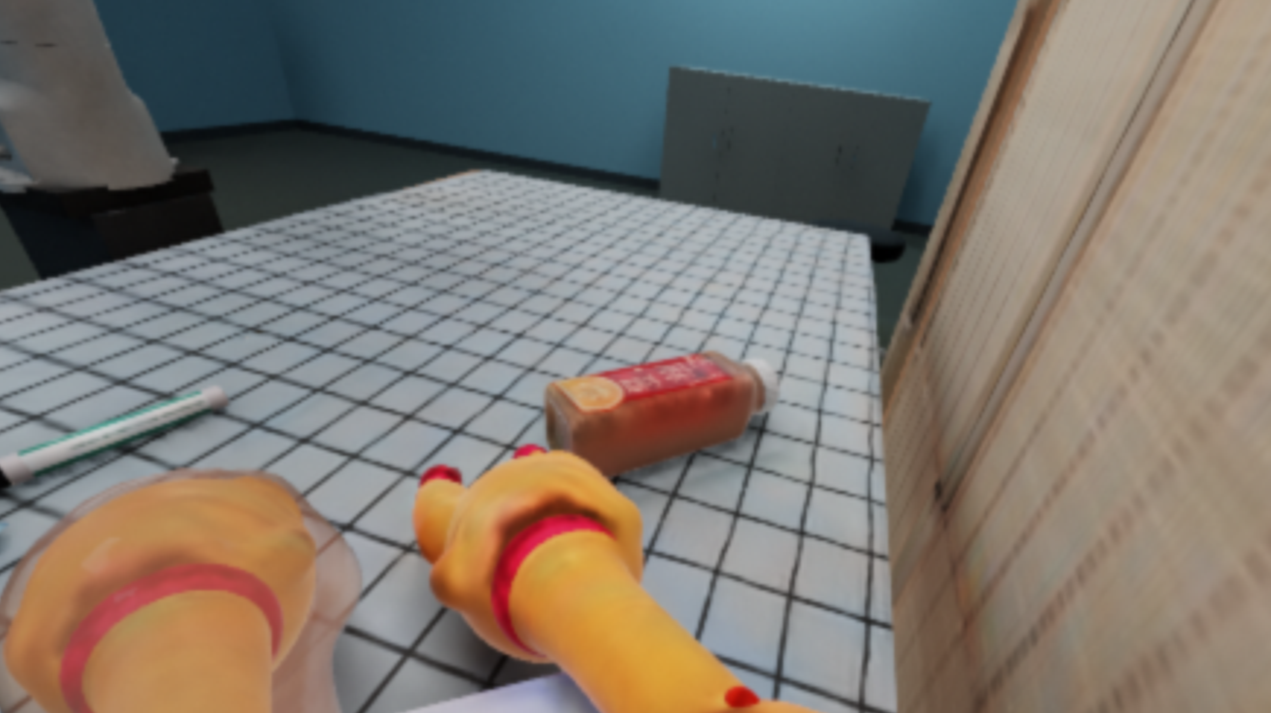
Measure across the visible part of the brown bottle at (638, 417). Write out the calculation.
Actual size ~ 15.1 cm
Opposite edges: (546, 436), (765, 393)
Size in pixels = sqrt((765 - 546)**2 + (436 - 393)**2) = 223 px
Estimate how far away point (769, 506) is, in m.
0.34
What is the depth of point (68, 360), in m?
0.39
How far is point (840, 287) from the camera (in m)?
0.69
